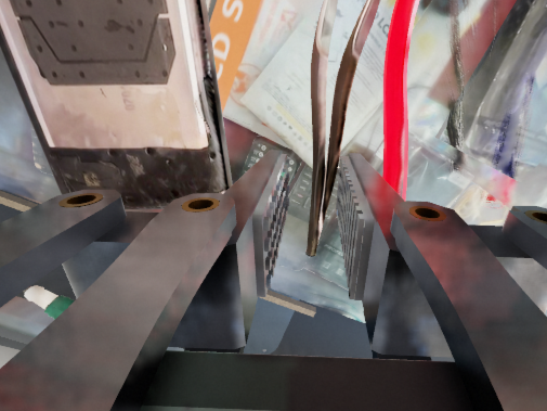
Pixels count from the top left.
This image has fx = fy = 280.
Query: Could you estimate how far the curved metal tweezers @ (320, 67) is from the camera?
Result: 0.097 m
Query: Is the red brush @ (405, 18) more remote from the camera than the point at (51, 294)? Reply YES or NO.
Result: NO
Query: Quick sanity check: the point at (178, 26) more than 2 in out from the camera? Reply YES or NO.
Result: YES
